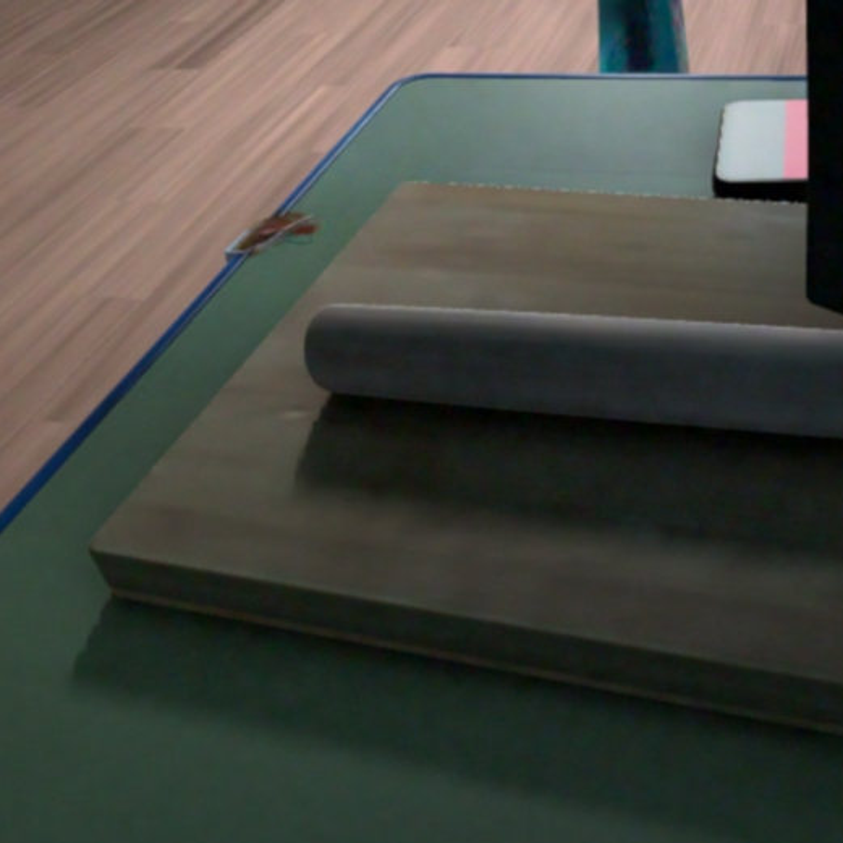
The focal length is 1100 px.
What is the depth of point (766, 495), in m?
0.27
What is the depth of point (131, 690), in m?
0.26
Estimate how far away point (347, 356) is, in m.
0.29
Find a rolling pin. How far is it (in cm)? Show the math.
Pixel: (678, 358)
Opposite edges: (751, 430), (759, 325)
Span in pixels = √((759 − 751)² + (430 − 325)²) = 105 px
Actual span ≈ 2.6 cm
Distance = focal length × actual span / span in pixels = 1100 × 2.6 / 105 = 27.2 cm
